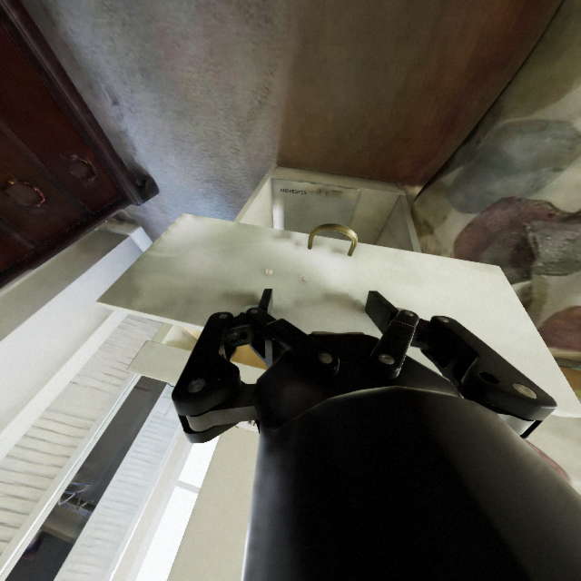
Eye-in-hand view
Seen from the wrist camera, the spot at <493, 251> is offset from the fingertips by 31.9 cm to the right.
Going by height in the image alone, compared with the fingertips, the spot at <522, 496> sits lower.
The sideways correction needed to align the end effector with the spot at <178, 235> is 16.3 cm to the left.
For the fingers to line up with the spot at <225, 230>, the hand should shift 10.8 cm to the left.
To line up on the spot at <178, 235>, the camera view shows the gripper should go up.
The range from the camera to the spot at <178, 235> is 21.7 cm.
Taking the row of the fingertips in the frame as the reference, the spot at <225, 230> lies above it.
